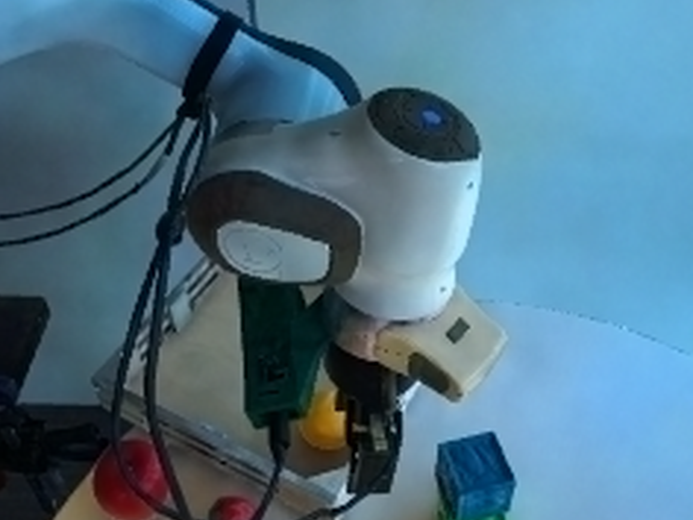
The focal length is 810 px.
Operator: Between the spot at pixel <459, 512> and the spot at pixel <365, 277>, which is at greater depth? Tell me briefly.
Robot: The spot at pixel <459, 512> is further.
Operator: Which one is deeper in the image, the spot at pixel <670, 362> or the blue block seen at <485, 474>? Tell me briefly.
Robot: The spot at pixel <670, 362>, by depth.
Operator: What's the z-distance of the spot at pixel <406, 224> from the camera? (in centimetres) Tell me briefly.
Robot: 47.3 centimetres or so.
